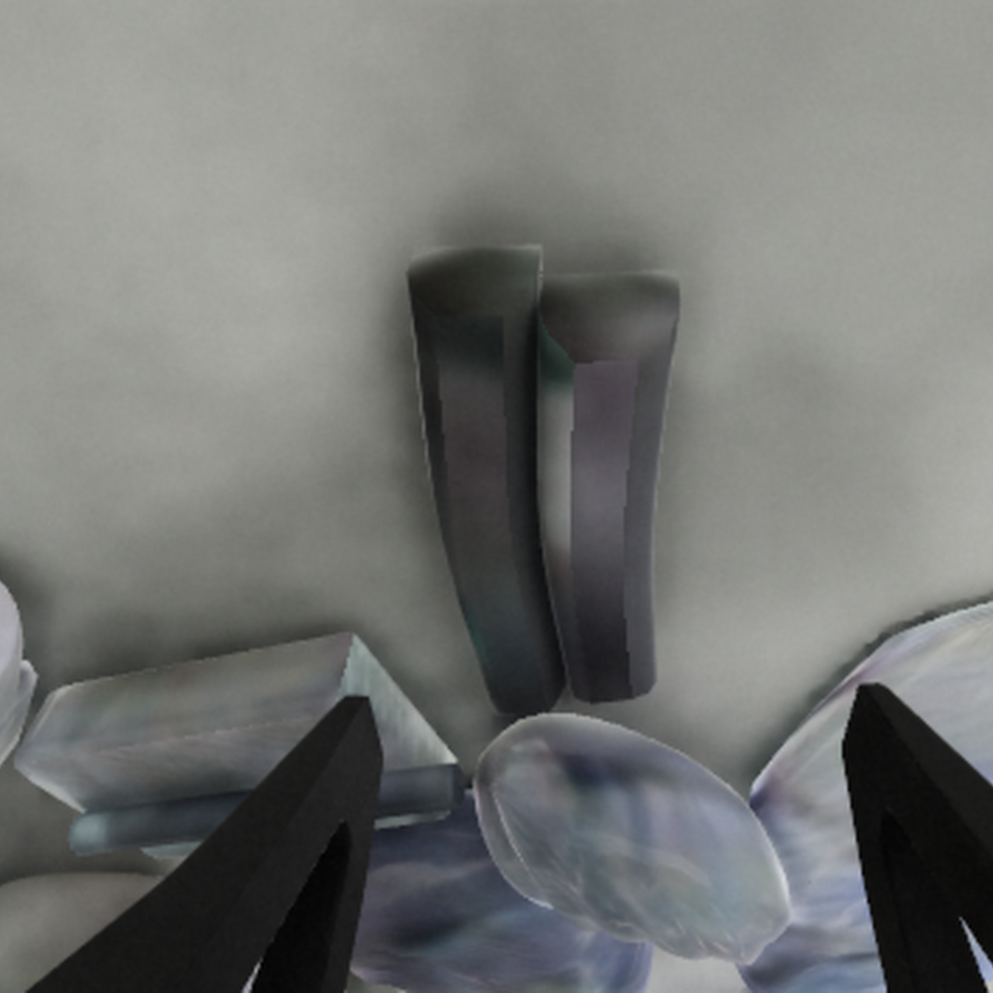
> Relative to where the hand is now, is the spot at pixel column 888, row 57 left or right?
Looks like right.
> In gripper-forward terms, how far away is the spot at pixel column 23, row 969 from the tips?
0.040 m along the approach axis.
> Tell me how far into the scene the spot at pixel column 888, row 57 sits, measured from the camera.
The camera is 0.097 m from the spot at pixel column 888, row 57.
> Determine the left-right offset of the spot at pixel column 23, row 969 from the fingertips.
Around 0.173 m to the left.
